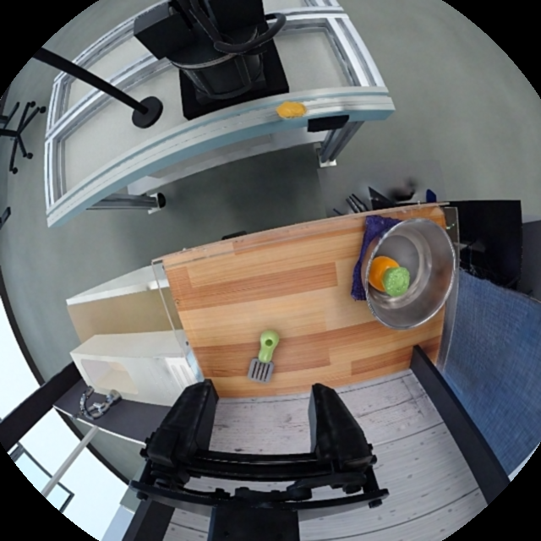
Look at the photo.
### Need depth of the spatula at (266, 343) from the camera. (in mm)
273mm

### Quick one: depth of point (388, 300)? (in mm)
246mm

### In this image, which is closer: the silver metal vessel at (419, 254) or point (199, 397)?
point (199, 397)

